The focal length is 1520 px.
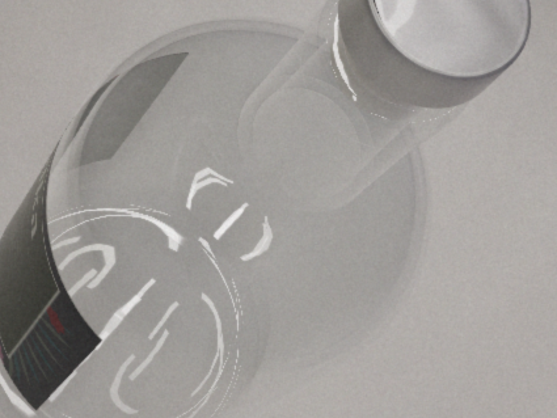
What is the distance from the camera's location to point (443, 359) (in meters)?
0.520

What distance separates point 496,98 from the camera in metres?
0.563

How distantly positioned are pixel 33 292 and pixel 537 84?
25.5cm

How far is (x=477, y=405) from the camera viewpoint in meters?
0.519

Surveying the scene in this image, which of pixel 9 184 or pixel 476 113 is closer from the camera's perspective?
pixel 9 184

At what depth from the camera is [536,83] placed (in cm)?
57.1

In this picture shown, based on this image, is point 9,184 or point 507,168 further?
point 507,168

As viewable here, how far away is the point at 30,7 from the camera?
0.509 meters

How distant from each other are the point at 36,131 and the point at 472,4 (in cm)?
25.2

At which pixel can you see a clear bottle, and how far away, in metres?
[205,144], 0.331 metres

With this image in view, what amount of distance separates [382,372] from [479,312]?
0.147 ft

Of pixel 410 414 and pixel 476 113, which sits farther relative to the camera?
pixel 476 113

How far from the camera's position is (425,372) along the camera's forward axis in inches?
20.32

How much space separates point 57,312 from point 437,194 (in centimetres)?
20.3

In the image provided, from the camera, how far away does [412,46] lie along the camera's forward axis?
0.263m

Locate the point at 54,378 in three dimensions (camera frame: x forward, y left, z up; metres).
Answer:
(0.402, 0.059, -0.045)

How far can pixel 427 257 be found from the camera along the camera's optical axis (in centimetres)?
53.1

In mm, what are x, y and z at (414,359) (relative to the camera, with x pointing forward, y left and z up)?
(516, -46, -51)
